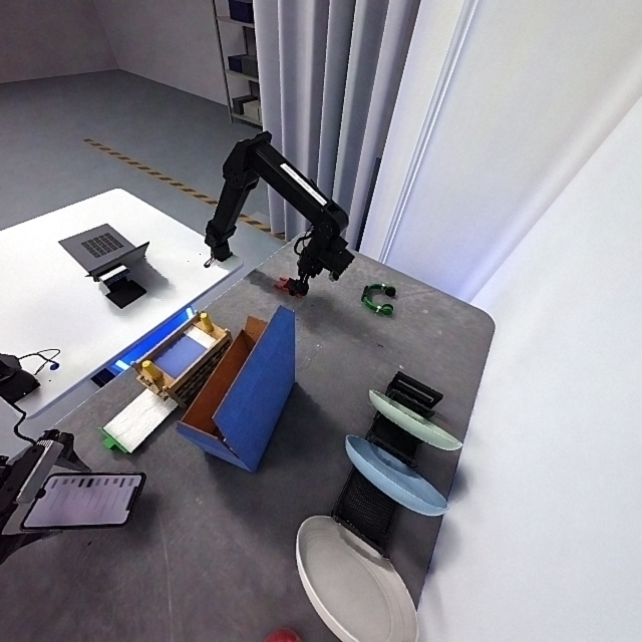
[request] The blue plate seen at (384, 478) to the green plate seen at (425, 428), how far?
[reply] Around 11.1 cm, point to point.
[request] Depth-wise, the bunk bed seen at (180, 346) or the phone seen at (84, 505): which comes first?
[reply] The phone is closer to the camera.
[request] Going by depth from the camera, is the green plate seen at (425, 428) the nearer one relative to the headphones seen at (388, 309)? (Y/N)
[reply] Y.
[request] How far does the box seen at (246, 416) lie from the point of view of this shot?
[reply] Estimated at 35.7 cm.
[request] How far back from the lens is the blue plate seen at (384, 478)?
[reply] 38.6 cm from the camera.
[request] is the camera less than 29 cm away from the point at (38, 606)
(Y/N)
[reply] N.
